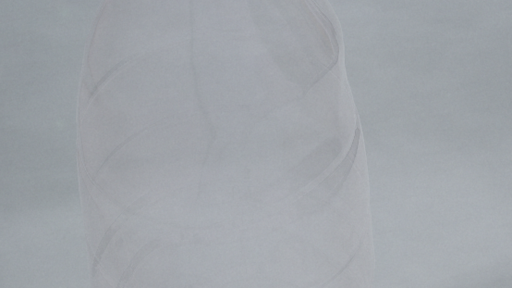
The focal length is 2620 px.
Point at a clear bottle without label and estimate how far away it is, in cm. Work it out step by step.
Pixel: (178, 99)
Edge pixels: (78, 190), (366, 165)
Size in pixels = sqrt((366 - 78)^2 + (190 - 165)^2) = 289 px
Real size ≈ 6.0 cm
Distance from the camera = focal length * real size / size in pixels = 2620 * 6.0 / 289 = 54.4 cm
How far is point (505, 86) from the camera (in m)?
0.750
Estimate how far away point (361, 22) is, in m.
0.770
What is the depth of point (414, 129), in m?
0.741
